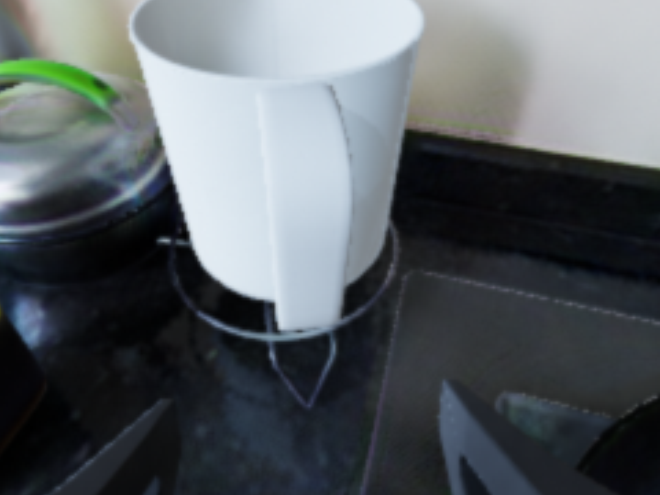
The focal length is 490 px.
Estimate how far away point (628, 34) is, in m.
0.28
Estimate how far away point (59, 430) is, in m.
0.24
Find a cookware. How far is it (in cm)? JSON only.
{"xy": [31, 177], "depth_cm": 26.1}
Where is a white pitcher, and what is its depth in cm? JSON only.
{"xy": [292, 182], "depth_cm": 14.5}
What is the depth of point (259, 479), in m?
0.23
